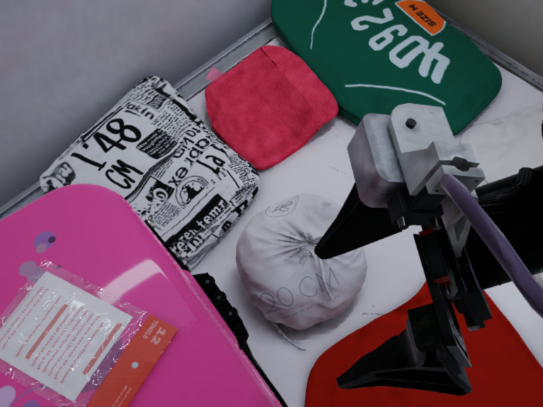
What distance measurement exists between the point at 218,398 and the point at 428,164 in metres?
0.340

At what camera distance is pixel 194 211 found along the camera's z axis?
85.9 cm

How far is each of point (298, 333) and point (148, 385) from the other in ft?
0.944

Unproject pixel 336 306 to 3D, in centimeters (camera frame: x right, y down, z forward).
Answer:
(7.7, 12.2, 74.4)

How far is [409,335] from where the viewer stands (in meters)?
0.320

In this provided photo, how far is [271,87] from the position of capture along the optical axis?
0.952 m

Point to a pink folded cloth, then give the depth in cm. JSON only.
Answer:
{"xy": [253, 121], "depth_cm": 94.1}

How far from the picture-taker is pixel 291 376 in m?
0.755

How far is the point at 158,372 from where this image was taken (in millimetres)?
537

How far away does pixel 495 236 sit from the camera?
20.2cm

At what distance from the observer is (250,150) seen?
0.920 m

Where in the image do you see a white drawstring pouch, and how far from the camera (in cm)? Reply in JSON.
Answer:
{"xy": [279, 270], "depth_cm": 73.2}

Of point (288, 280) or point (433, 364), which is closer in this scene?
point (433, 364)

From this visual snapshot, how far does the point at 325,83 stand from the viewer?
0.958 metres

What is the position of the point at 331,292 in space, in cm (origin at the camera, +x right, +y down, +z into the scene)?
(7.1, 10.4, 73.8)

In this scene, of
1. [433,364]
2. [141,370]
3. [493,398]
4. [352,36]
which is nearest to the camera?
[433,364]

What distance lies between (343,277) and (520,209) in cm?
42.0

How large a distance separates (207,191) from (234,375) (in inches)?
14.73

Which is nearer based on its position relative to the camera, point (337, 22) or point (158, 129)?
point (158, 129)
